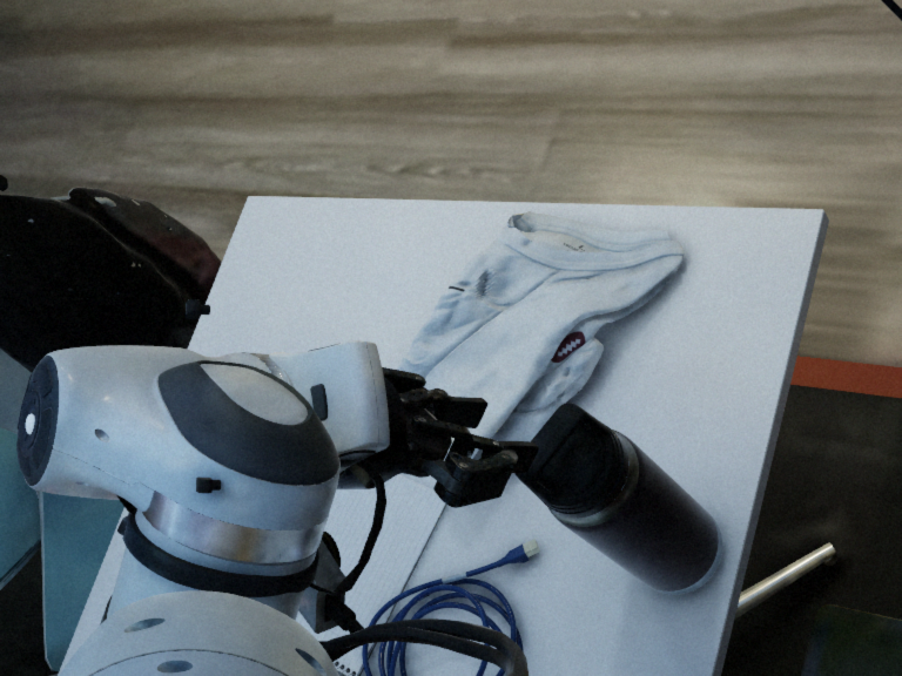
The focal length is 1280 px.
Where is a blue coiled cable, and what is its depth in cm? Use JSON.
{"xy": [532, 546], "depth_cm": 121.5}
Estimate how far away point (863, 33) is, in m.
2.166
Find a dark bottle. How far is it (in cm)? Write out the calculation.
Pixel: (685, 546)
Endpoints: (614, 562), (677, 484)
Apparent size = √((677 - 614)² + (562 - 484)²) = 100 px
Physical size ≈ 8.3 cm
Distance = focal length · physical size / apparent size = 1280 · 8.3 / 100 = 106.2 cm
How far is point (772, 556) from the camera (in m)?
1.857
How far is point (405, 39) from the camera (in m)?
2.747
